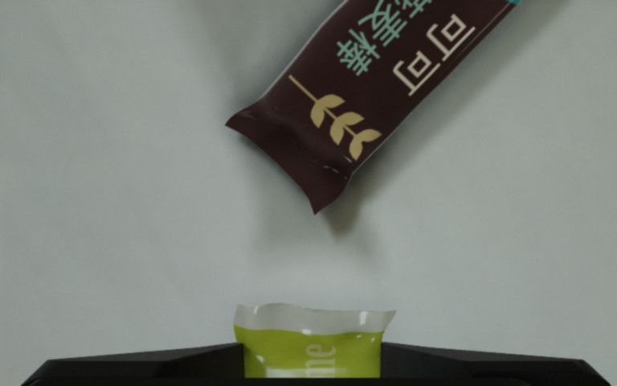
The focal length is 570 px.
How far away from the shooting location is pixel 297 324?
0.470ft

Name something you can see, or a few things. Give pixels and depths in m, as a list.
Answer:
- dark brown candy bar [373, 58]: 0.149 m

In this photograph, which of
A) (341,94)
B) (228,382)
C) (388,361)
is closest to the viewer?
(228,382)

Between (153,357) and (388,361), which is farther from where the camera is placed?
(388,361)

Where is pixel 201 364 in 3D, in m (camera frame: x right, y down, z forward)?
(-0.019, 0.030, 0.098)

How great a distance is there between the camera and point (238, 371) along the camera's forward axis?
13.3 centimetres

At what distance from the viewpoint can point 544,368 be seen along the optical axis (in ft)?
0.251

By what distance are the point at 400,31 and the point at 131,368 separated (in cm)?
10.7

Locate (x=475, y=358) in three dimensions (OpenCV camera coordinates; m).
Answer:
(0.025, 0.025, 0.084)

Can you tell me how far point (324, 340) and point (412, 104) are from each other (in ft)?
0.220

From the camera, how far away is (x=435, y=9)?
0.144 metres

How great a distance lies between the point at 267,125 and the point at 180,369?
91mm

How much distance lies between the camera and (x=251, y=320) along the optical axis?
0.142m

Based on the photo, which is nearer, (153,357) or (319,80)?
(153,357)

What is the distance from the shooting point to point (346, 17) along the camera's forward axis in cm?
14.6

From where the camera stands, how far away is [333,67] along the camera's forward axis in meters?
0.150

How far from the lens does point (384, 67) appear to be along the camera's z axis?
5.89 inches

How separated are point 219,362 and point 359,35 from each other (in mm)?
88
